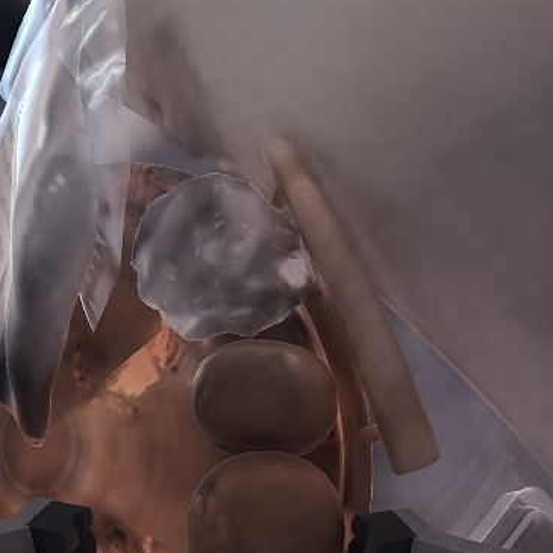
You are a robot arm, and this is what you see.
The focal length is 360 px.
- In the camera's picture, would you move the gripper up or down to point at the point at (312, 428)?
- Up.
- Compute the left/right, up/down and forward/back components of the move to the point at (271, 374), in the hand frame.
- Right by 0.014 m; up by 0.040 m; forward by 0.017 m.
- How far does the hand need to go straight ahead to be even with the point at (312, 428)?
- 0.017 m.
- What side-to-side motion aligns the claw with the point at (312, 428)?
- Right by 0.026 m.
